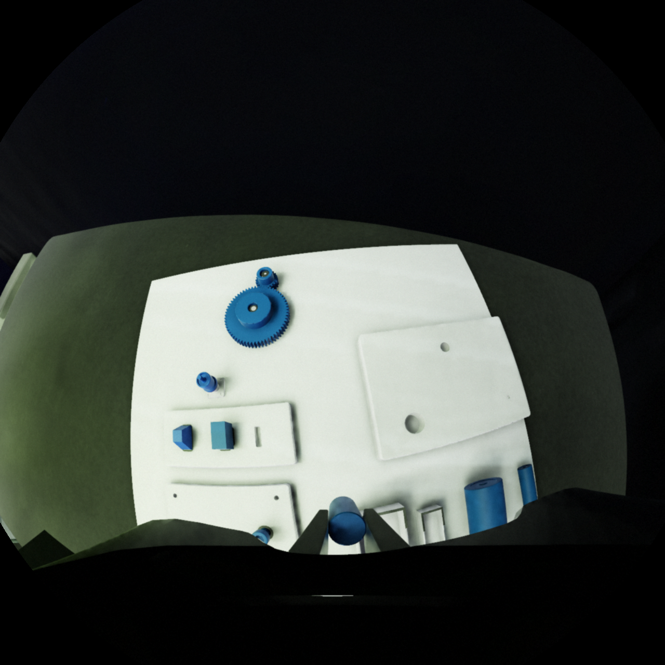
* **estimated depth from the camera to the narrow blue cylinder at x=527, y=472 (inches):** 7
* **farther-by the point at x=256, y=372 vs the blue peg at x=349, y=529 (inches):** 5
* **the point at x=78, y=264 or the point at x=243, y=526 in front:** point at x=243, y=526
